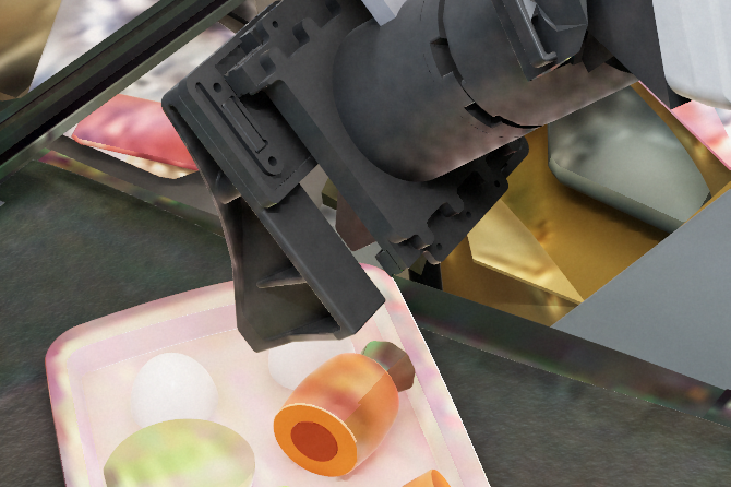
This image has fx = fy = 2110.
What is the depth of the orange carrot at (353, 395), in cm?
82.7
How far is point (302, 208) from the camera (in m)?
0.696
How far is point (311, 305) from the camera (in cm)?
72.6
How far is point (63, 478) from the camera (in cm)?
81.1
